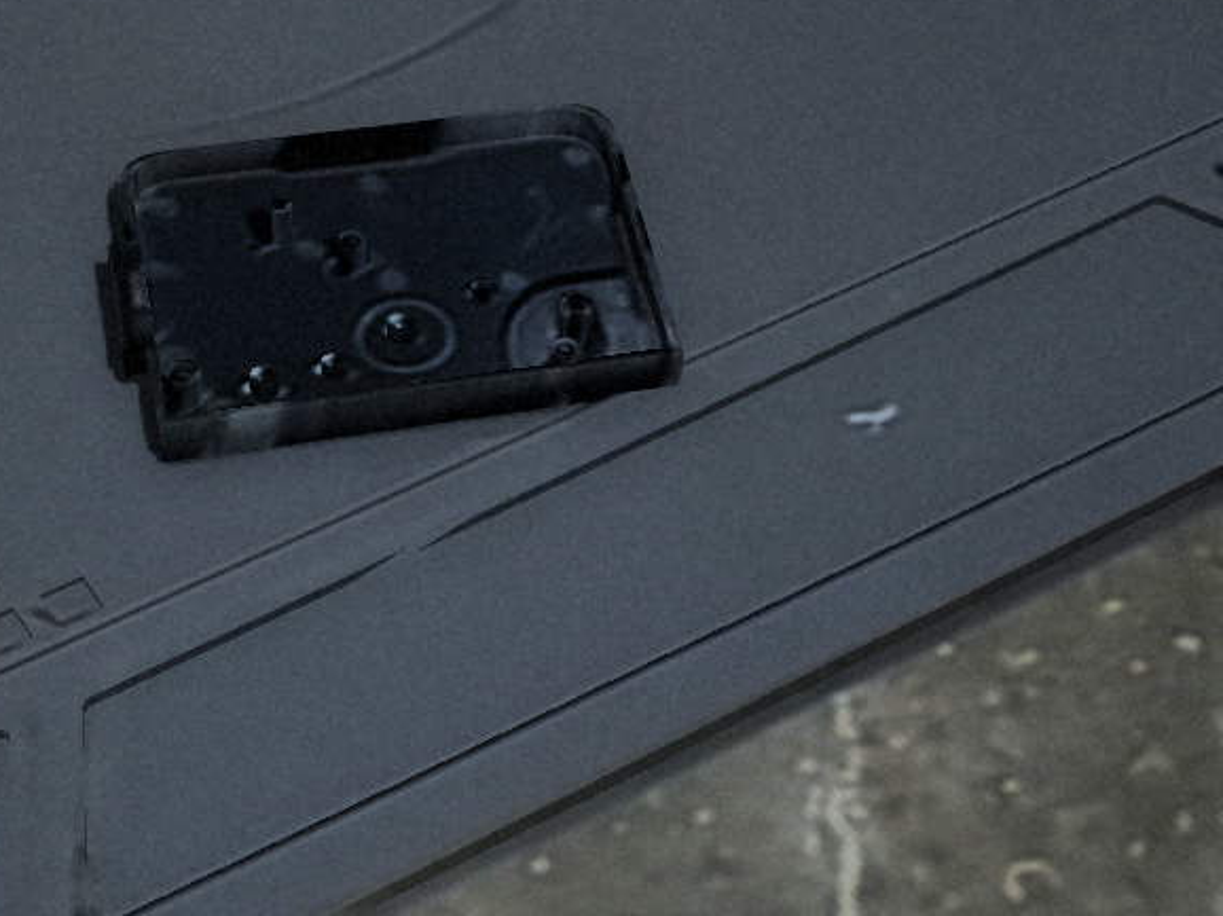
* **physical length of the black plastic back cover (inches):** 2.4
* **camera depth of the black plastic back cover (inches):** 17.7
